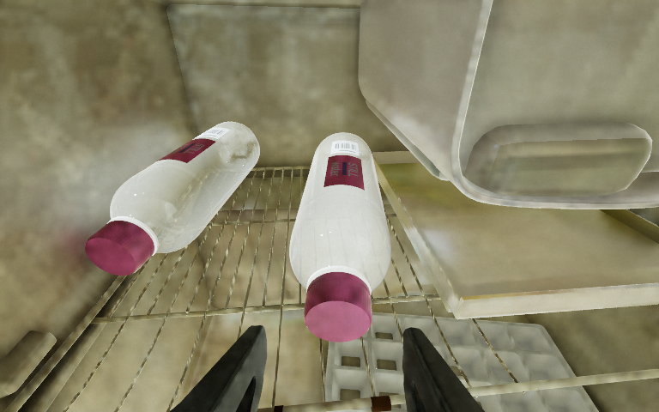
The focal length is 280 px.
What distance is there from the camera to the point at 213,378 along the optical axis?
6.8 cm

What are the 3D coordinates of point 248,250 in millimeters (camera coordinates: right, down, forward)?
(-99, 54, 336)

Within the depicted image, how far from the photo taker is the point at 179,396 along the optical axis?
0.271 metres

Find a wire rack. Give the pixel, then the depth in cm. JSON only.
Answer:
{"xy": [377, 403], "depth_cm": 11.5}

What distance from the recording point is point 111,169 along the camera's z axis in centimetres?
18.9

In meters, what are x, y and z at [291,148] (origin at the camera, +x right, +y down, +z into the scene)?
(-0.048, -0.073, 0.349)

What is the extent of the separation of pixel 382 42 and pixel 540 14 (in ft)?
0.363

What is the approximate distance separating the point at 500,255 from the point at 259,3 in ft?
0.998

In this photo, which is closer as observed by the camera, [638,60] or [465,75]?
[465,75]

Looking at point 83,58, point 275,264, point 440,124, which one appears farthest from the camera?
point 275,264

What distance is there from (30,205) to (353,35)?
294 mm

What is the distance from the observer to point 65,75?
155mm

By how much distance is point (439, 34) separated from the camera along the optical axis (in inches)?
4.53

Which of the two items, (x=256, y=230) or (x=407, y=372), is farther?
(x=256, y=230)

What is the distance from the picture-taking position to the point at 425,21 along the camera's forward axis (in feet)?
0.420

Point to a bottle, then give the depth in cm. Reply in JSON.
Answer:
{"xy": [201, 170], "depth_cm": 21.0}

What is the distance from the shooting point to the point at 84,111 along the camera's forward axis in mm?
167

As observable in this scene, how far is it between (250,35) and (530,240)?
1.042 ft

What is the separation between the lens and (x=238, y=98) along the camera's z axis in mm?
314
